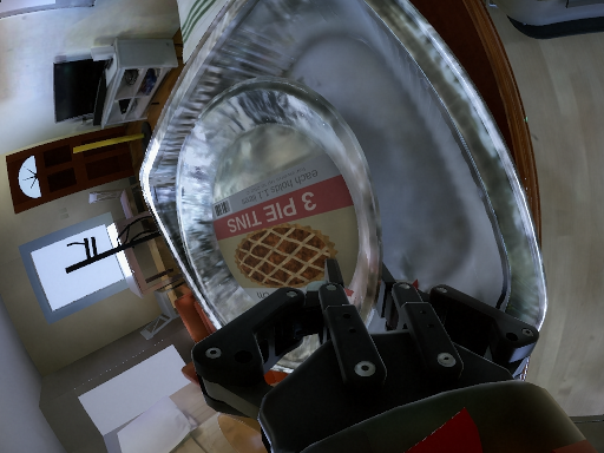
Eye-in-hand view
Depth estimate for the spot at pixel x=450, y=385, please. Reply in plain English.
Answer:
Maybe 6.1 cm.
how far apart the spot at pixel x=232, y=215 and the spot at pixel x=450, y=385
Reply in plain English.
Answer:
I get 22.8 cm.
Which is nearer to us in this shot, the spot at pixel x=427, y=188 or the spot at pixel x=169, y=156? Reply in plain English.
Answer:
The spot at pixel x=427, y=188.
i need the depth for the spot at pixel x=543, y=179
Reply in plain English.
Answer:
Roughly 21.3 cm from the viewpoint.
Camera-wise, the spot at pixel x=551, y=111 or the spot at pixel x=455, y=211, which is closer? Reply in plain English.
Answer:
The spot at pixel x=455, y=211 is nearer the lens.
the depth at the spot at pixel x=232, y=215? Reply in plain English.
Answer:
It's 25.4 cm away.
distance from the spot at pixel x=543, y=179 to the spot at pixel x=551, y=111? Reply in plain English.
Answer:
Just about 7.6 cm.
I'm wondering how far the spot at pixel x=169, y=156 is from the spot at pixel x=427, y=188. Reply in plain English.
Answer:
My estimate is 23.6 cm.
